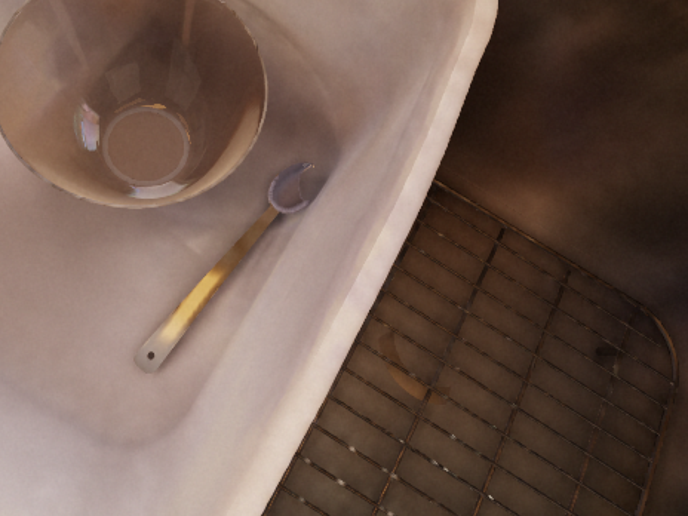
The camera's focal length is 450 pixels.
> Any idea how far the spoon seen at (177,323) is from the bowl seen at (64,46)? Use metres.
0.209 m.
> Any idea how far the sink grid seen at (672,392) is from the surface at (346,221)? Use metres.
0.374 m.
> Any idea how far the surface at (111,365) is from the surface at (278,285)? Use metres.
0.137 m.
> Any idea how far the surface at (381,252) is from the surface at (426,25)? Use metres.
0.149 m.
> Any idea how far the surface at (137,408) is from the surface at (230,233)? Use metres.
0.142 m.
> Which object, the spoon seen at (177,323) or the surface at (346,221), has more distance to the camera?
The spoon seen at (177,323).
